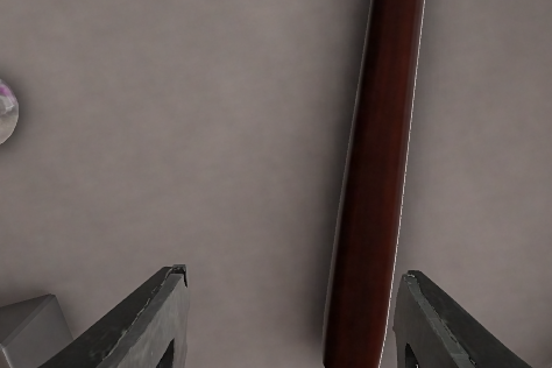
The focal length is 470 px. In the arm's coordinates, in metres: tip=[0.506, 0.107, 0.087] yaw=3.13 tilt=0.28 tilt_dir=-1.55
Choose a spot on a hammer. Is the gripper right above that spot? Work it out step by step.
Hammer: at (380, 75)
Going straight down, the gripper lands at: (295, 186)
Offset right in the picture ≈ 0.025 m
Offset up in the picture ≈ 0.042 m
Picture right, in the arm's axes = (cos(yaw), sin(yaw)) = (cos(3.13), sin(3.13)) = (-1.000, 0.012)
Picture up, in the arm's axes = (-sin(yaw), cos(yaw)) = (-0.012, -1.000)
Move = offset right × picture right + offset up × picture up = 0.025 × (-1.000, 0.012) + 0.042 × (-0.012, -1.000) = (-0.026, -0.042) m
Goal = tip + move = (0.506, 0.107) + (-0.026, -0.042) = (0.480, 0.065) m
Distance to move = √((-0.026)² + (-0.042)²) = 0.049 m
Lined up (within 0.02 m)? 0.049 ≥ 0.02, so no
